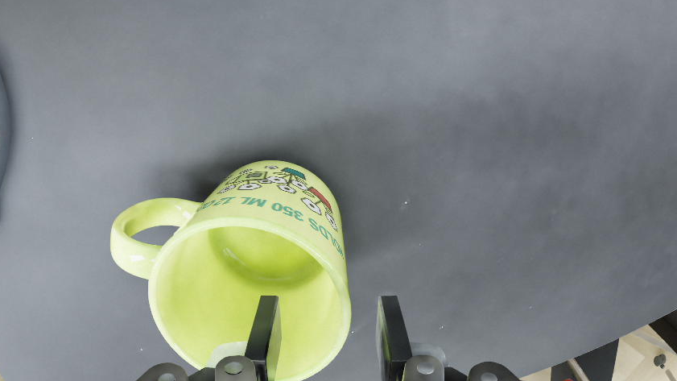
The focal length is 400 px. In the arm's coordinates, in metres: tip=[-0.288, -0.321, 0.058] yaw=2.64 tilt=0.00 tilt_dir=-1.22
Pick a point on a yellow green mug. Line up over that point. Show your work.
Yellow green mug: pixel (267, 224)
Where the gripper would land: (329, 223)
Gap right in the picture ≈ -0.022 m
Gap up in the picture ≈ 0.036 m
Picture right, in the arm's axes = (cos(yaw), sin(yaw)) = (cos(2.64), sin(2.64)) = (-0.877, 0.481)
Picture up, in the arm's axes = (-sin(yaw), cos(yaw)) = (-0.481, -0.877)
Move = gap right × picture right + gap up × picture up = -0.022 × (-0.877, 0.481) + 0.036 × (-0.481, -0.877) = (0.002, -0.042) m
New position = tip + move = (-0.288, -0.321) + (0.002, -0.042) = (-0.286, -0.363) m
Length of the move = √(0.002² + (-0.042)²) = 0.042 m
Lined up before moving (within 0.02 m)? 0.042 ≥ 0.02, so no
